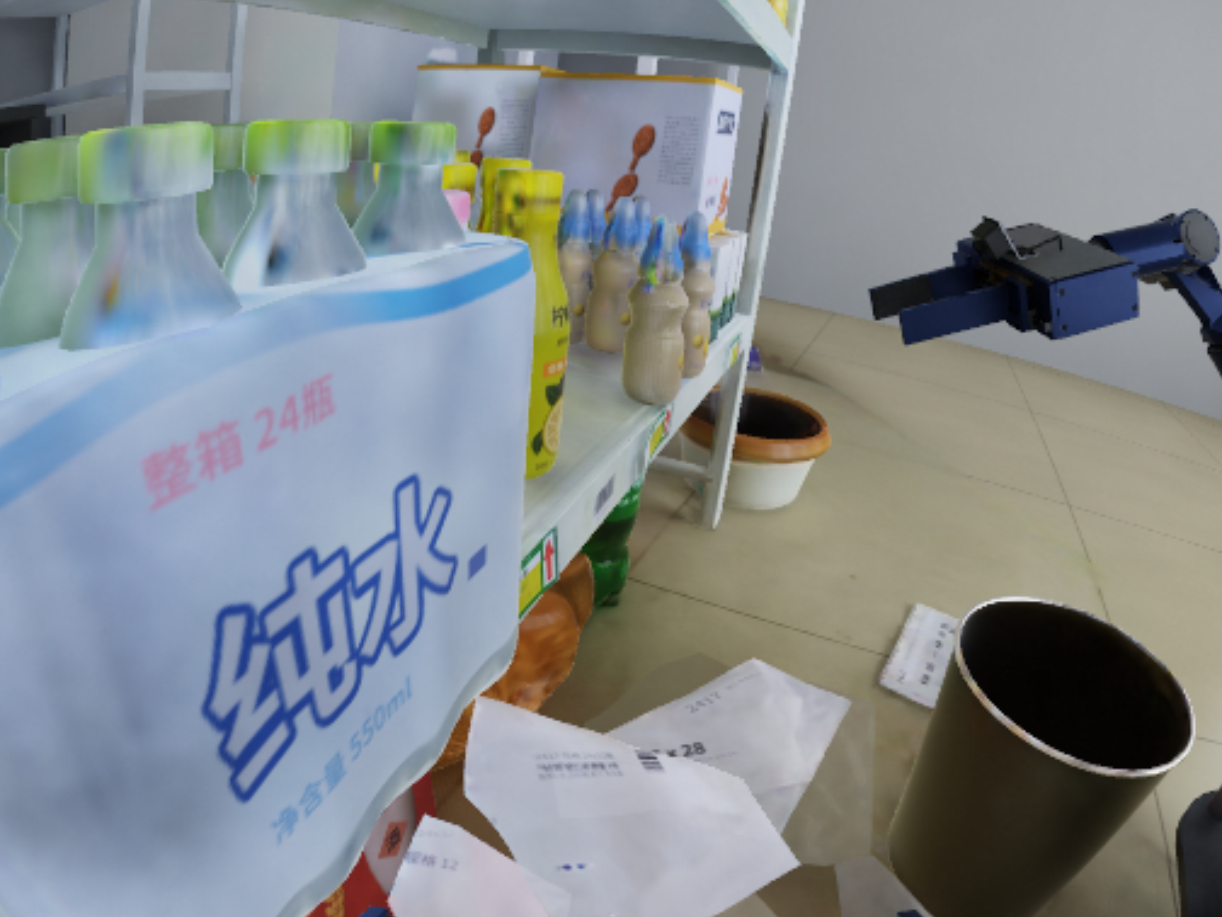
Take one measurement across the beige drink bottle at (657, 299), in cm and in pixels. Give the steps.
Real size ≈ 16.1 cm
Endpoints: (648, 404), (665, 225)
Size in pixels = √((665 − 648)² + (404 − 225)²) = 180 px
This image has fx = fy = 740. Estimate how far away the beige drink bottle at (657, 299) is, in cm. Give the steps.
Depth = focal length × real size ÷ size in pixels = 740 × 16.1 ÷ 180 = 66.2 cm
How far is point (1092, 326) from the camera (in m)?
0.468
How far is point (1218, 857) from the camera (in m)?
0.342
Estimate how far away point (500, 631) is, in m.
0.302
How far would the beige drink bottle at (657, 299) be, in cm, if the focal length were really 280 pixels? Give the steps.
Depth = focal length × real size ÷ size in pixels = 280 × 16.1 ÷ 180 = 25.0 cm
